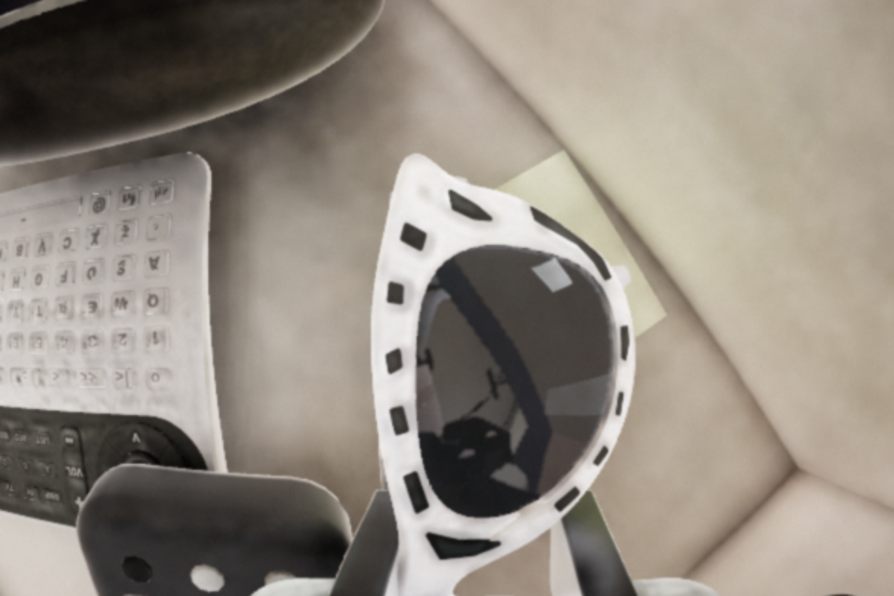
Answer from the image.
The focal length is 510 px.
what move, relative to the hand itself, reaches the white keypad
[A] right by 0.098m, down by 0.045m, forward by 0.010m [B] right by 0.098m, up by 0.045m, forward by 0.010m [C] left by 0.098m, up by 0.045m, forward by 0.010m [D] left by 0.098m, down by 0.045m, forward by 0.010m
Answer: C
